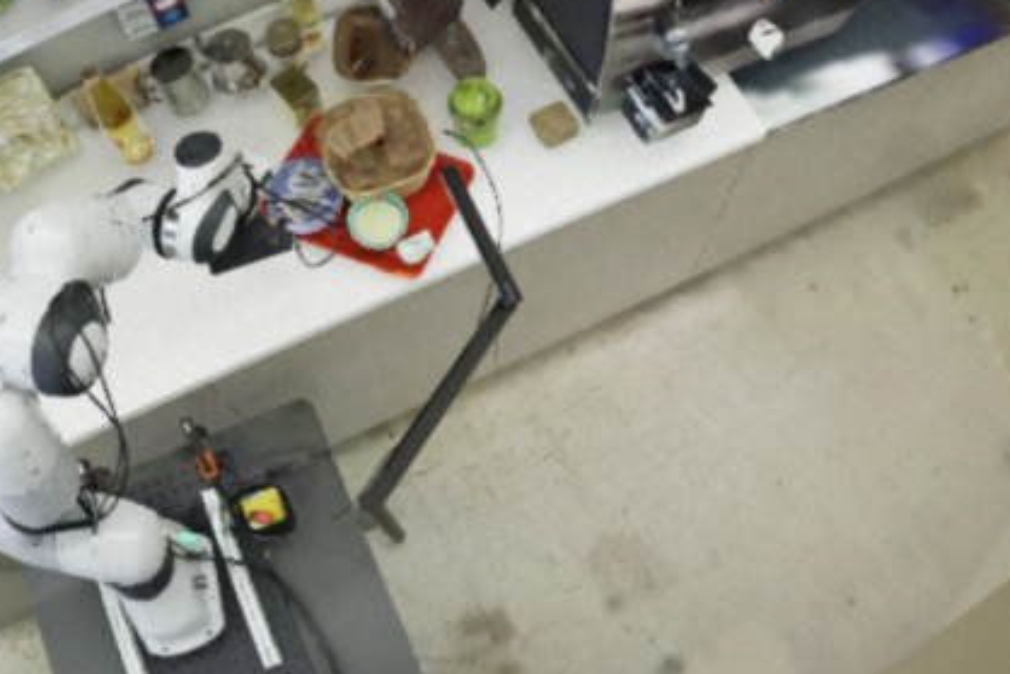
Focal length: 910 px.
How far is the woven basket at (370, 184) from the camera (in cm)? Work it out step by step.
Actual size: about 21.2 cm
Opposite edges: (324, 165), (432, 129)
Size in the image = sqrt((432 - 324)^2 + (165 - 129)^2) = 114 px
Distance = focal length * actual size / size in the image = 910 * 21.2 / 114 = 169.2 cm
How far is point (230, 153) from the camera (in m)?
1.22
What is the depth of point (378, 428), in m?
2.44
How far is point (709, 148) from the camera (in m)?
1.76
